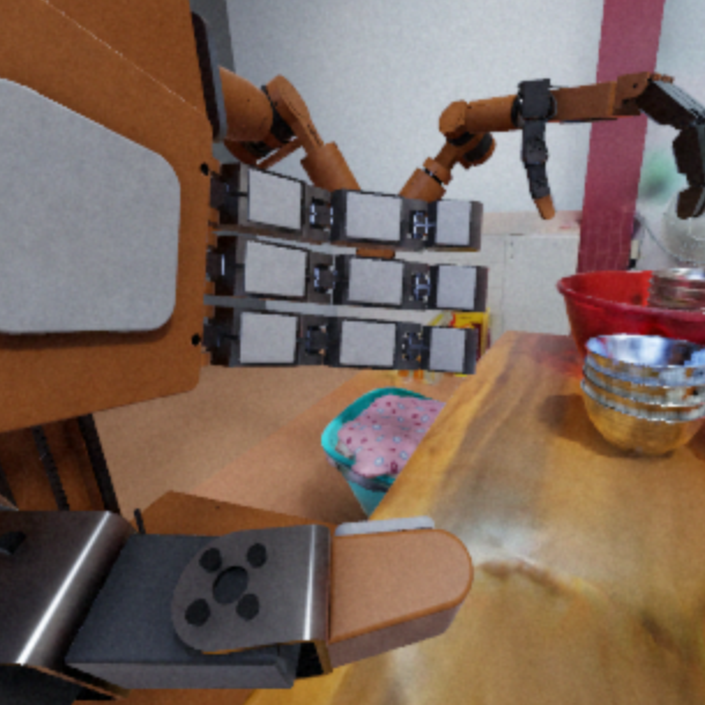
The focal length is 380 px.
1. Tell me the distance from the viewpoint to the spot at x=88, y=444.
71 cm.
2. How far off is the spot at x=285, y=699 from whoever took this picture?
22 cm.
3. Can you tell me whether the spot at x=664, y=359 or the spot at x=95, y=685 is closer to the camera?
The spot at x=95, y=685.
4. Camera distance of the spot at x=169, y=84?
47 cm.
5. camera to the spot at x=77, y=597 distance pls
8 cm.
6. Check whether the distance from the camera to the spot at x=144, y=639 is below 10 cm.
Yes.
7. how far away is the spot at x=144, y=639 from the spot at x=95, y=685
2 cm.
